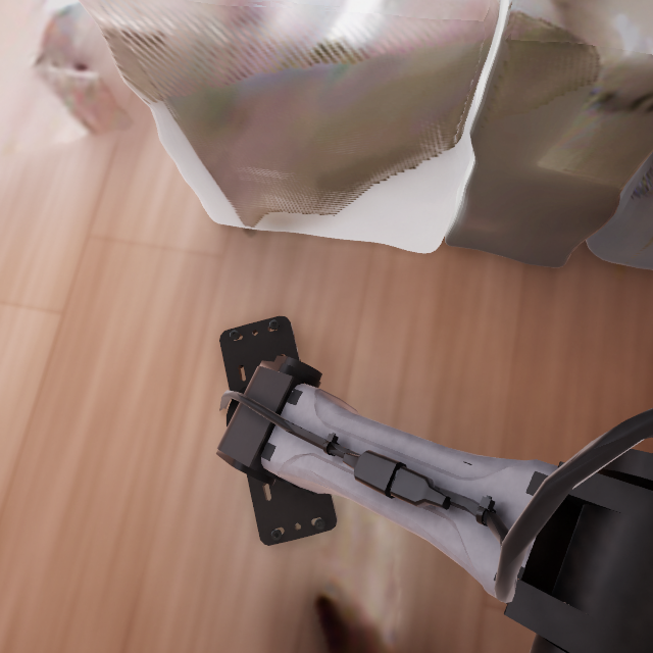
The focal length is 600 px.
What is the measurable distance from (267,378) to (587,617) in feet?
0.834

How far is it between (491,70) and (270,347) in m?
0.312

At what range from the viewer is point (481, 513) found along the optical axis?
261mm

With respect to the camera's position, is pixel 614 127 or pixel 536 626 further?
pixel 614 127

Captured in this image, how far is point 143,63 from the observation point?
1.256ft

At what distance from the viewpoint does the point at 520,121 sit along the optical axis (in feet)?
1.245

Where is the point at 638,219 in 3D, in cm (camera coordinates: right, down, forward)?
(25.4, -8.7, 49.1)

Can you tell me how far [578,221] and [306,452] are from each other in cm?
30.0

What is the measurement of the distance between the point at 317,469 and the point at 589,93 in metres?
0.269

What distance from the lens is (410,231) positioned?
545 millimetres

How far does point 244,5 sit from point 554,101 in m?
0.187

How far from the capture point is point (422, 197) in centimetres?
48.0

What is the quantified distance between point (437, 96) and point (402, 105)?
0.93 inches

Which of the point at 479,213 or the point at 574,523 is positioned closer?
the point at 574,523

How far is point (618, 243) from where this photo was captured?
532 millimetres

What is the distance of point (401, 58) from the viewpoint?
329 millimetres

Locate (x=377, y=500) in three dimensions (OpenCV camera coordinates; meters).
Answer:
(0.027, 0.091, 0.316)

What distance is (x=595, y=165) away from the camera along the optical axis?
0.415 metres

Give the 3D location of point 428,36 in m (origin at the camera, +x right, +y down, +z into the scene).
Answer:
(0.052, -0.148, 0.307)

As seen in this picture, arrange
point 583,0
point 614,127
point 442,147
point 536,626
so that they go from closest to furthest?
1. point 536,626
2. point 583,0
3. point 614,127
4. point 442,147

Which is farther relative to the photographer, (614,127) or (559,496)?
(614,127)

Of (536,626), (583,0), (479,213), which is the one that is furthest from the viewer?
(479,213)

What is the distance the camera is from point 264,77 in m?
0.363
